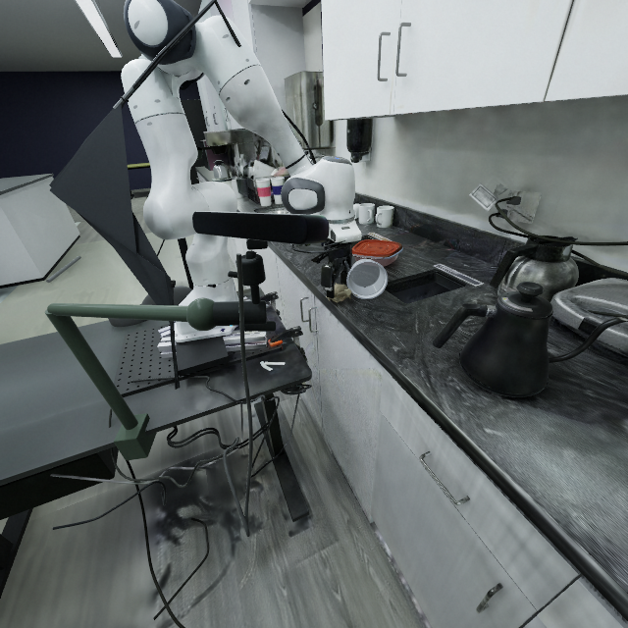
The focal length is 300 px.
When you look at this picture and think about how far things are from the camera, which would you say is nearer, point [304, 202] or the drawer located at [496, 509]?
drawer located at [496, 509]

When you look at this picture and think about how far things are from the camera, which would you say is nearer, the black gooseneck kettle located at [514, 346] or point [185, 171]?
black gooseneck kettle located at [514, 346]

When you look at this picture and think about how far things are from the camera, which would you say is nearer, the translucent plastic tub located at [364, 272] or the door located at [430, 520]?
door

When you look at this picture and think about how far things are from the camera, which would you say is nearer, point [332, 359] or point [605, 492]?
point [605, 492]

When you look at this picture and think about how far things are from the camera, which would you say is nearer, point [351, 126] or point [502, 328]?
point [502, 328]

